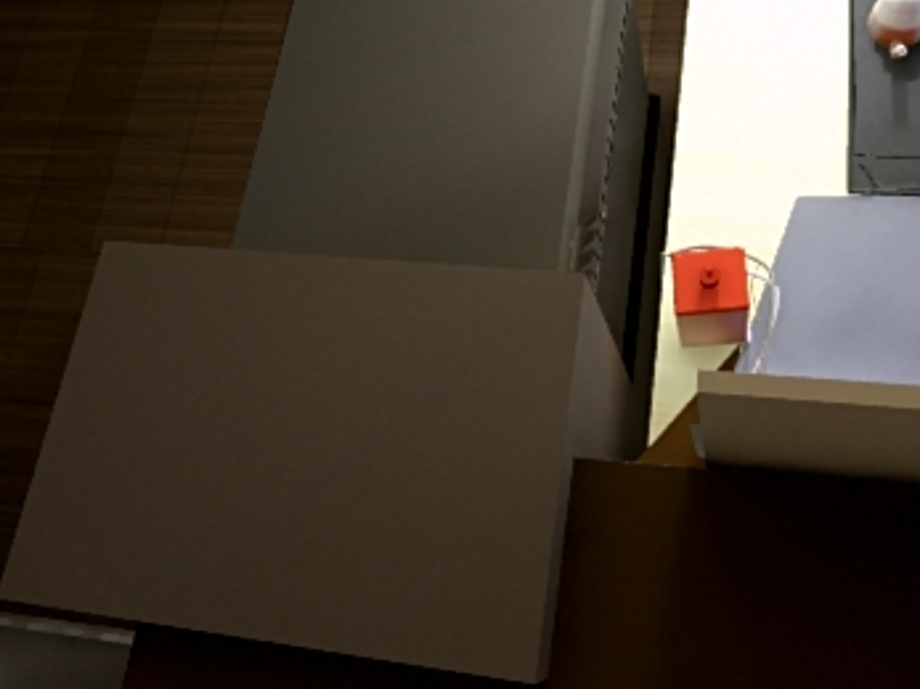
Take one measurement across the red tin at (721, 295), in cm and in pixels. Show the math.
Real size ≈ 6.9 cm
Opposite edges: (673, 300), (750, 293)
Size in pixels = √((750 − 673)² + (300 − 293)²) = 77 px
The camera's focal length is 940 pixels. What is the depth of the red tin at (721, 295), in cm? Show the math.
Distance = focal length × real size / size in pixels = 940 × 6.9 / 77 = 84.2 cm
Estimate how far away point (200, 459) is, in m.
0.738
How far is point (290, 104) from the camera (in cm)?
100.1
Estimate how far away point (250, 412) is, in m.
0.745
